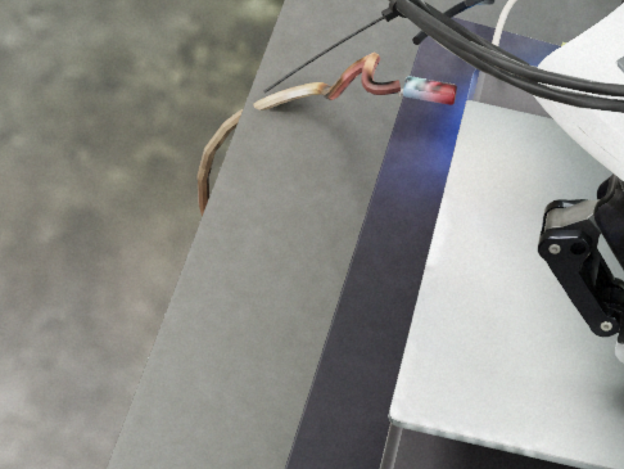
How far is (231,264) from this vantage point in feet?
6.825

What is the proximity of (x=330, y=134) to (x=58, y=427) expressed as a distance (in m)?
1.032

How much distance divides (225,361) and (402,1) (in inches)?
16.32

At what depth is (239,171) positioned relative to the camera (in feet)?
6.921

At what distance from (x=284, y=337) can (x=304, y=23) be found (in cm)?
19.1

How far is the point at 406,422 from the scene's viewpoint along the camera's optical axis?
179.4cm

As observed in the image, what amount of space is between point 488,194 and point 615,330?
0.161 m

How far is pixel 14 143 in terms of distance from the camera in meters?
3.243

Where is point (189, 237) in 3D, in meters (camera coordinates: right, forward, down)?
(-0.095, 3.213, 0.002)

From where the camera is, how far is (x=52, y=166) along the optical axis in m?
3.235

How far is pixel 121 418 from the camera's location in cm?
312.8

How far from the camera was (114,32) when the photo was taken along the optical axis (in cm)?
330.3

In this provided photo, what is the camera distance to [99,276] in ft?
10.460

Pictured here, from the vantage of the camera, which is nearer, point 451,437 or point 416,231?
point 451,437

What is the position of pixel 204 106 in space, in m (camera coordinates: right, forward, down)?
(-0.085, 3.275, -0.102)

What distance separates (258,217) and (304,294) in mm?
50

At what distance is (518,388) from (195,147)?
4.764 feet

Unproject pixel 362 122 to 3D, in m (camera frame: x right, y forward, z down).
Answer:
(0.026, 2.131, -0.058)

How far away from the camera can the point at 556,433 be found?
1.802 metres
